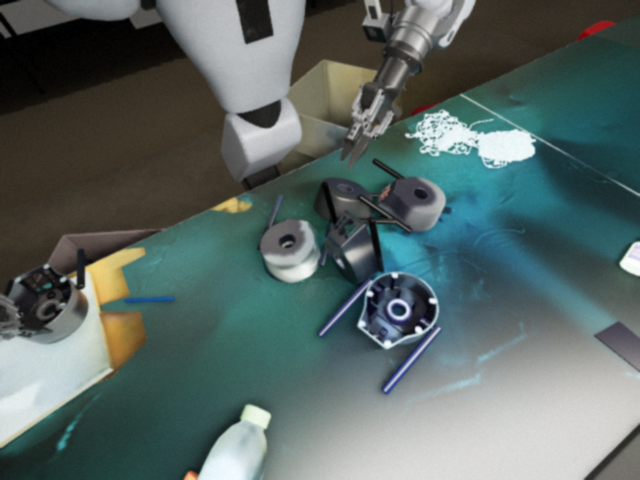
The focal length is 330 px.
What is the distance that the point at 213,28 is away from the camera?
0.591 meters

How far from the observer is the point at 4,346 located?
2.071 ft

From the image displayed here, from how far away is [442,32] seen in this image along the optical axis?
0.506 meters

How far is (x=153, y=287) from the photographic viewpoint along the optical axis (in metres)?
0.700

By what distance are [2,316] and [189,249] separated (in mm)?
324

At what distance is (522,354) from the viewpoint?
562mm

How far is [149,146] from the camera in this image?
226.7 centimetres

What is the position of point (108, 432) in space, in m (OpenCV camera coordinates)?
(-0.342, 0.311, 0.539)

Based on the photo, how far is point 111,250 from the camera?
1.071 metres

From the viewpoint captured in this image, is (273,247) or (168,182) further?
(168,182)

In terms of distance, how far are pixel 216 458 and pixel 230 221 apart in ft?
1.617

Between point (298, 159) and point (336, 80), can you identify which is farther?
point (336, 80)

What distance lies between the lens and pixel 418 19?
19.91 inches

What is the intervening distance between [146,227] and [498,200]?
5.621 feet

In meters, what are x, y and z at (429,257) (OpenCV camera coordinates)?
(0.227, 0.036, 0.692)

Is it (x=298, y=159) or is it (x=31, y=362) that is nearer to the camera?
(x=31, y=362)

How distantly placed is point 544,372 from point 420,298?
22.2cm
